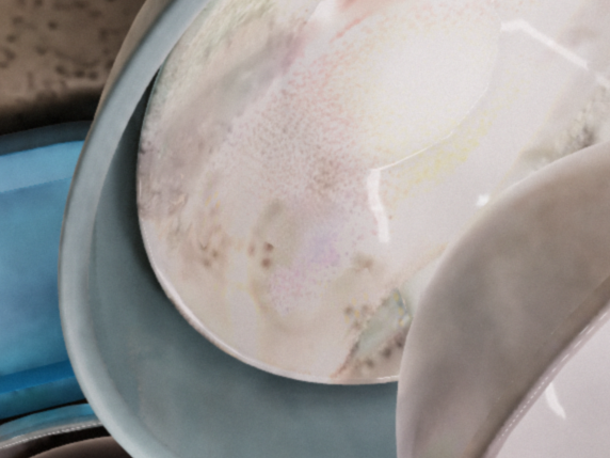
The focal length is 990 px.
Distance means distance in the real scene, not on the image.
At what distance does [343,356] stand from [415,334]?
138 mm

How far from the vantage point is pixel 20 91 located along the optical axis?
0.932 feet

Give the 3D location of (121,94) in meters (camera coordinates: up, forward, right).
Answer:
(0.025, 0.184, -0.034)

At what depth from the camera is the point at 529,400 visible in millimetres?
138

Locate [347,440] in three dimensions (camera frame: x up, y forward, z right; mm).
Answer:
(-67, 313, 13)

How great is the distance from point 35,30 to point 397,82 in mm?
110

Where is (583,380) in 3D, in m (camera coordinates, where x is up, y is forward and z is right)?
(-0.036, 0.238, 0.067)

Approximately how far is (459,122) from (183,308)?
115mm

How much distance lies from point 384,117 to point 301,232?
0.04 meters

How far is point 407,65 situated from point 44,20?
11.0cm

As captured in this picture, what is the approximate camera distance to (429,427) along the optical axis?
161 millimetres

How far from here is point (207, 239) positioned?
11.20 inches

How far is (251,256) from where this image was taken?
30.2 cm

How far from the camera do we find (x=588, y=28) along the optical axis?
30.4 cm

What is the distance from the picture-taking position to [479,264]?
169 mm

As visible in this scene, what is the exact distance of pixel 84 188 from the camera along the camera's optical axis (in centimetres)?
19.4

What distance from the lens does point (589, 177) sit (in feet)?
0.54

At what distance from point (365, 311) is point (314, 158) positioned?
0.05 m
